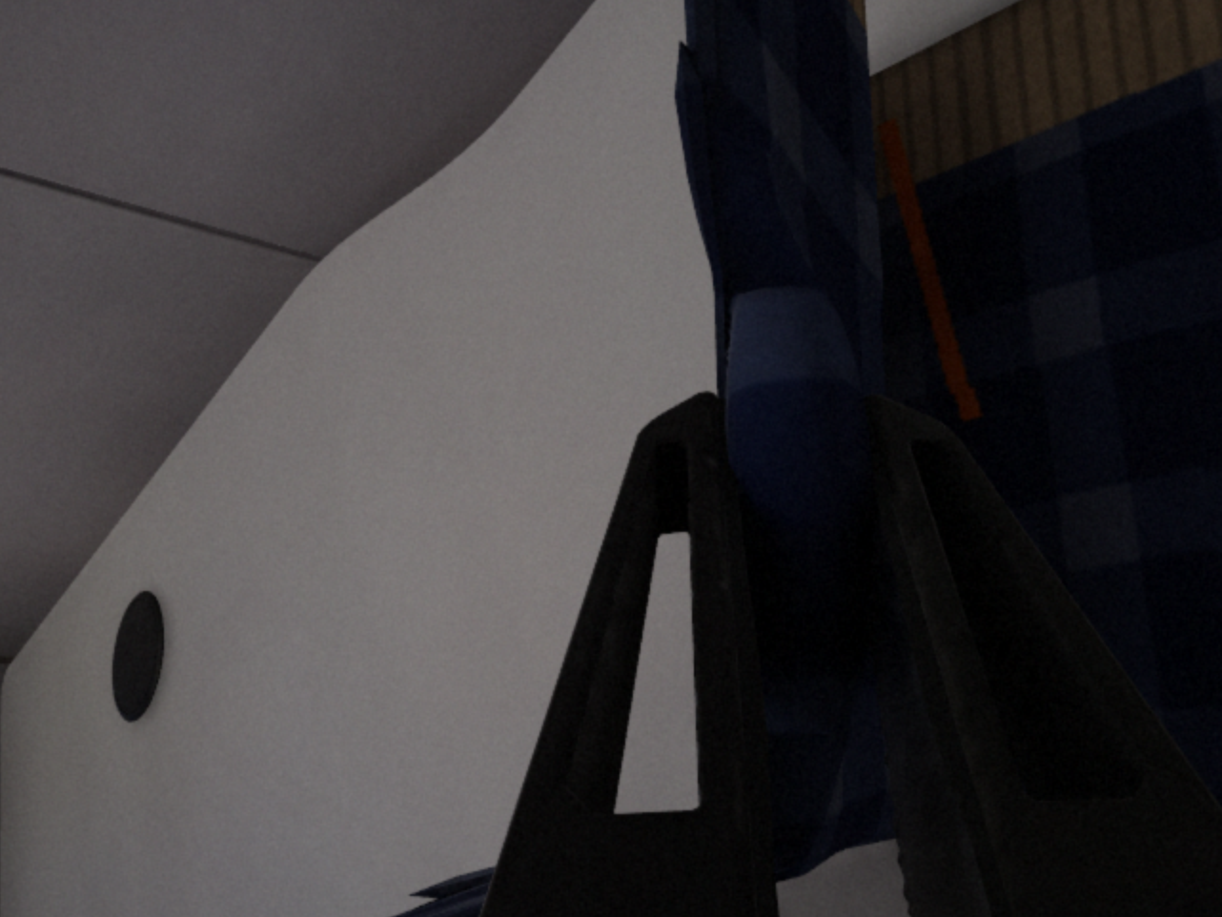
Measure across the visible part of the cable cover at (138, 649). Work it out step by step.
True span ~ 5.8 cm
Edges: (138, 593), (138, 718)
Span in the image = 718 - 593 = 125 px
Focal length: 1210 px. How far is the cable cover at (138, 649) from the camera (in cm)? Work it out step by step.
Distance from the camera = focal length * true span / span in the image = 1210 * 5.8 / 125 = 56.1 cm
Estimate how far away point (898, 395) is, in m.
0.258
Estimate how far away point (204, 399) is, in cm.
61.3
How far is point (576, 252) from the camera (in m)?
0.360
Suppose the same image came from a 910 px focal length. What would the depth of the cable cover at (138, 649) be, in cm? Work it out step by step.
Distance from the camera = focal length * true span / span in the image = 910 * 5.8 / 125 = 42.2 cm
